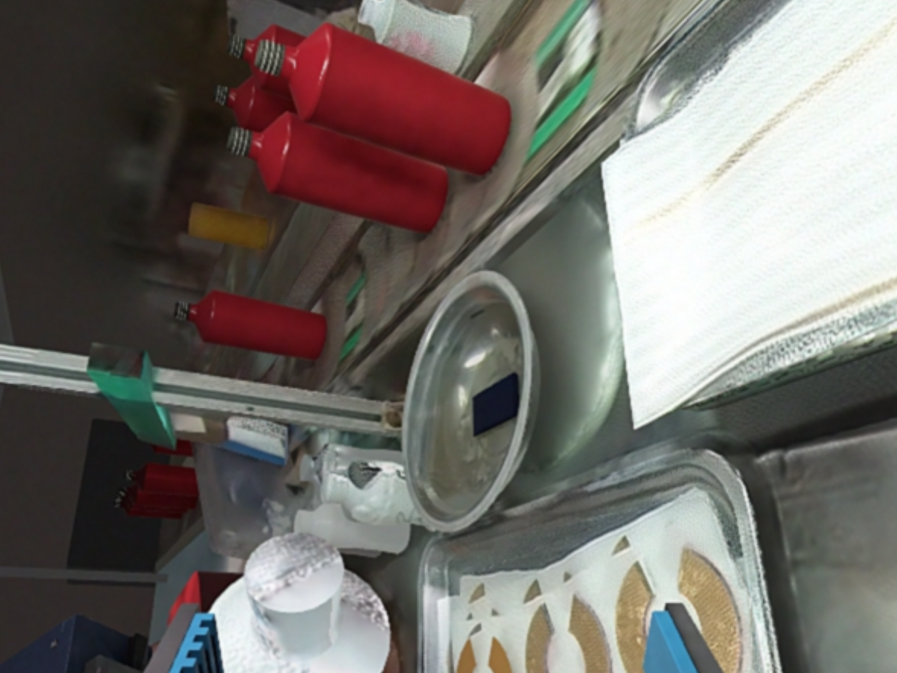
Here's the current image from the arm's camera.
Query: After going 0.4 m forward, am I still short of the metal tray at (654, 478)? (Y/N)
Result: N
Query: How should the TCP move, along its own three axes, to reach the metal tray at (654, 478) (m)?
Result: 0.123 m to the right; 0.086 m down; 0.211 m forward
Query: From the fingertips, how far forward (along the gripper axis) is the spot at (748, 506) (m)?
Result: ~0.156 m
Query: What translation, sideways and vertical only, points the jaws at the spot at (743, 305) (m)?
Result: 0.143 m to the right; 0.017 m up
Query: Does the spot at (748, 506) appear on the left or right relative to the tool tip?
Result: right
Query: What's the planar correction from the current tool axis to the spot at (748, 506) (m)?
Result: 0.147 m to the right; 0.068 m down
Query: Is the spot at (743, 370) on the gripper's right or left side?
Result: right
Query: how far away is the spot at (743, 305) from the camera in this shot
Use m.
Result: ~0.307 m
